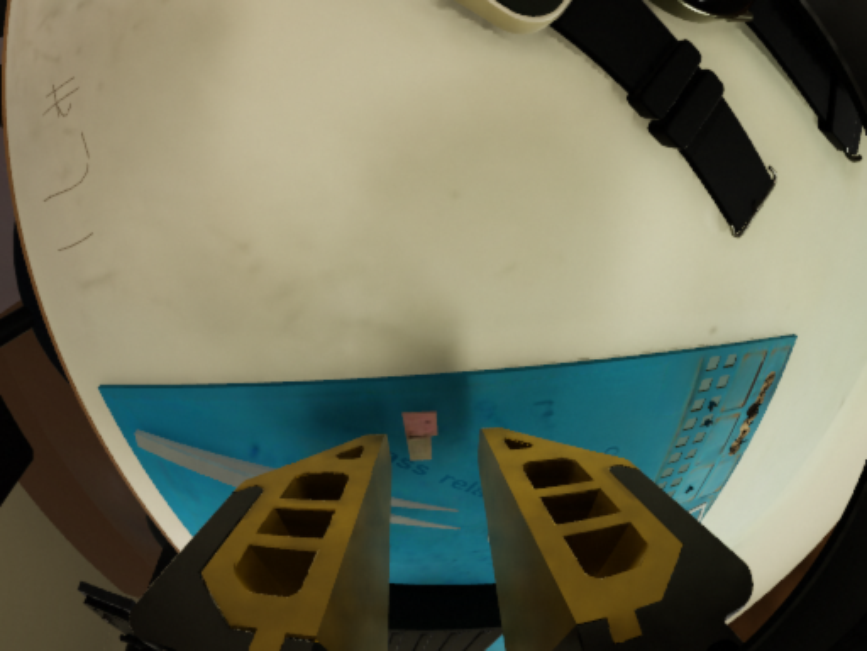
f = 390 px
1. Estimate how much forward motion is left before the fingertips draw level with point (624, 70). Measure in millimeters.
11
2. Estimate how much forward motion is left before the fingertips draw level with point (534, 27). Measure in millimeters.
6
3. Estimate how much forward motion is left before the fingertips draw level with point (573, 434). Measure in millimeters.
10
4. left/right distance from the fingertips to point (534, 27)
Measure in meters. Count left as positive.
-0.019
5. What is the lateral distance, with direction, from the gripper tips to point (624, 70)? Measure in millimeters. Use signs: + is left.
-40
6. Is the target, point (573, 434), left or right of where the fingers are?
right
